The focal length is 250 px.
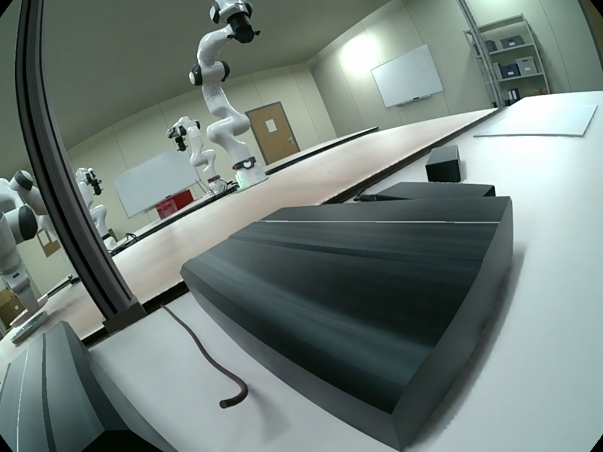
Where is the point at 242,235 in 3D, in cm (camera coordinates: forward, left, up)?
(23.9, 5.7, -0.9)

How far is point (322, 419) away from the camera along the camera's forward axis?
88 mm

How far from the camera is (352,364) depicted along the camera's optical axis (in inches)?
2.56

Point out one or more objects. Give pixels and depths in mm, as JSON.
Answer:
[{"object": "flat white panel", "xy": [558, 116], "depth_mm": 355}, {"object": "plate", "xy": [35, 324], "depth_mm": 396}, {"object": "small adapter", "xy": [449, 168], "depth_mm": 269}]

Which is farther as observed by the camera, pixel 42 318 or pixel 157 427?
pixel 42 318

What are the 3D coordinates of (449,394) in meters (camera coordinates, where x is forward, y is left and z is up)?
(0.074, -0.060, -0.069)

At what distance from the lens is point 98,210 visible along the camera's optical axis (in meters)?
1.60

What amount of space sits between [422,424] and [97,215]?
7.541ft

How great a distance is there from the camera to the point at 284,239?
18.3 cm

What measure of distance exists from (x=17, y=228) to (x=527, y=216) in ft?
3.15

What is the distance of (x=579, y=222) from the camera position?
4.15 inches

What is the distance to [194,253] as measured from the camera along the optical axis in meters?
0.46

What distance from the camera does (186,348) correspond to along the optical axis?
17.2cm

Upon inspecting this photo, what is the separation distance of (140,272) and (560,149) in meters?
0.83

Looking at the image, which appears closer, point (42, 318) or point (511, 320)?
point (511, 320)

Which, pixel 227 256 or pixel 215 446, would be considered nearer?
pixel 215 446

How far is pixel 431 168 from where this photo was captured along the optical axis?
0.28 m

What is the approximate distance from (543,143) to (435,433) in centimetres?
45.9
